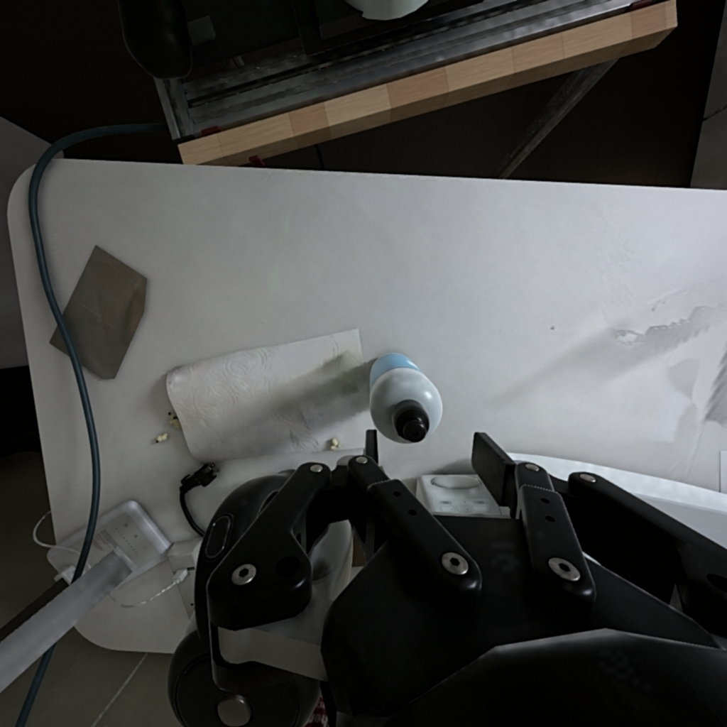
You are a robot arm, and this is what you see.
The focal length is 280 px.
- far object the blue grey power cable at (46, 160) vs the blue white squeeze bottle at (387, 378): The blue grey power cable.
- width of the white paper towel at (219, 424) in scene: 16.3 cm.
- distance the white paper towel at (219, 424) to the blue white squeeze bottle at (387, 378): 29.6 cm.
